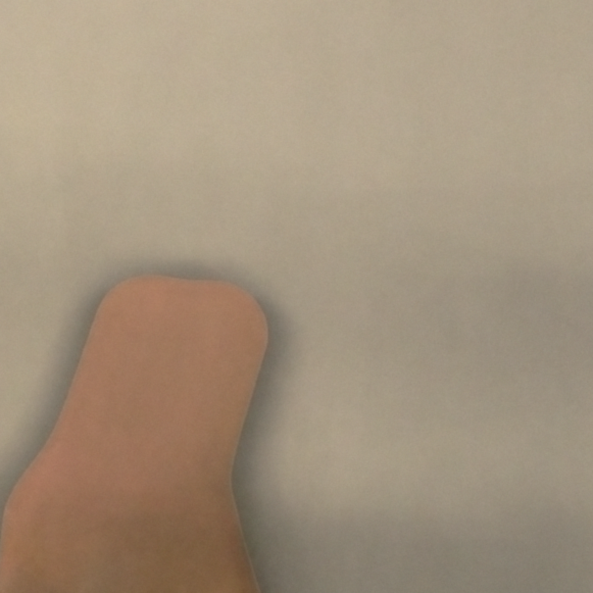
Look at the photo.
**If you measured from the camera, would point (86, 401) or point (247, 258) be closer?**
point (86, 401)

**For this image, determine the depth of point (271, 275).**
roughly 202 mm

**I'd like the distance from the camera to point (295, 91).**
roughly 210 mm

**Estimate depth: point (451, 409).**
roughly 202 mm

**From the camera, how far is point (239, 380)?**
roughly 175 mm

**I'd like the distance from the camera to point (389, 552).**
roughly 195 mm

